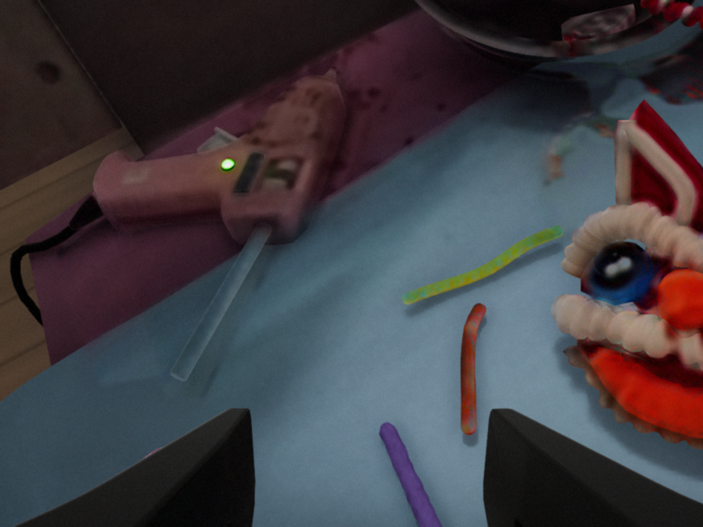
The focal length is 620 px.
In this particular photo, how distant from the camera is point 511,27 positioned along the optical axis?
1.045 feet

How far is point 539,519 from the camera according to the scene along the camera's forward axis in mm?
60

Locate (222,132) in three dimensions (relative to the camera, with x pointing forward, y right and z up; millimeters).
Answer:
(313, -66, 67)

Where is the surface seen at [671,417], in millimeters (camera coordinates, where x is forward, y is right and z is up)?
(180, 93, -45)

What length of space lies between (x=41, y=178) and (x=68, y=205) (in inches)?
6.33

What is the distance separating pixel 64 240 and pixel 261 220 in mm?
111

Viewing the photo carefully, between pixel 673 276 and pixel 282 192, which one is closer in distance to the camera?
pixel 673 276

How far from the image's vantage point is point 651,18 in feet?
0.898

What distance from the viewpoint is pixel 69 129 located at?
31.4 centimetres

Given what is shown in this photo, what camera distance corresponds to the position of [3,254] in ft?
4.748

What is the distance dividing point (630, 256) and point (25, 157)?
285 millimetres

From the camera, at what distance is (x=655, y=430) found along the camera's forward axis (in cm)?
18.9

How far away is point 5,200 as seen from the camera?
1.565 metres

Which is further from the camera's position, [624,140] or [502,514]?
[624,140]

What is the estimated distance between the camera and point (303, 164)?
0.281 metres

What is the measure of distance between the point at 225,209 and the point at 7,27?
0.124 meters

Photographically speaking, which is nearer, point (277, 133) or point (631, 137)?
point (631, 137)
